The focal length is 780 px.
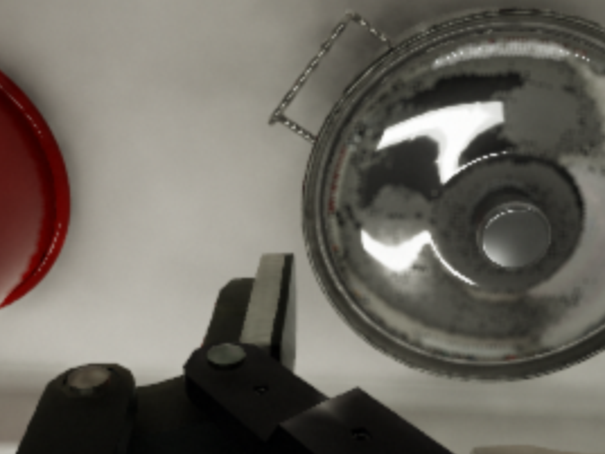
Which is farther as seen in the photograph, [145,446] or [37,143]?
[37,143]

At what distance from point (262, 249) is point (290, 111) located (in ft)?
0.146

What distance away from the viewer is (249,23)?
0.694 feet

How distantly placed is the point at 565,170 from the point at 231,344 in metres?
0.098

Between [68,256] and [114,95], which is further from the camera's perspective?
[68,256]

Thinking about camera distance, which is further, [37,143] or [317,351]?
[317,351]

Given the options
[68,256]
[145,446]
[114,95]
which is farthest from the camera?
[68,256]

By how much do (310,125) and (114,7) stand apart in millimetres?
62

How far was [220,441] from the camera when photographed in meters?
0.111

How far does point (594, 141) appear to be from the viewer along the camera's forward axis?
0.176 metres

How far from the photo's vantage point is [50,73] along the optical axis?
0.220 metres

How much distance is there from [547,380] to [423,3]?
0.129 metres

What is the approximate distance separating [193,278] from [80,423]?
0.143m

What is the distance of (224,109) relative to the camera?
222 mm

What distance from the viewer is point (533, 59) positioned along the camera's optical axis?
6.76 inches

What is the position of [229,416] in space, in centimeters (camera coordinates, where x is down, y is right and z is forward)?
(2.5, -1.0, 10.3)

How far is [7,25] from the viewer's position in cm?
21.5

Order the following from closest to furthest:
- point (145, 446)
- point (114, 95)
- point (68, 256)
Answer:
point (145, 446), point (114, 95), point (68, 256)

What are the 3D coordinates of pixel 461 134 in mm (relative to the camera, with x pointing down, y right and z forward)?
(-21, 37, 176)

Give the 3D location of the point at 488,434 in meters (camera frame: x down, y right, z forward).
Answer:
(0.066, 0.059, 0.246)

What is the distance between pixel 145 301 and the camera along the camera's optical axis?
0.248 m

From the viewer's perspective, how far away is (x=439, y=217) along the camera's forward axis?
0.601 feet
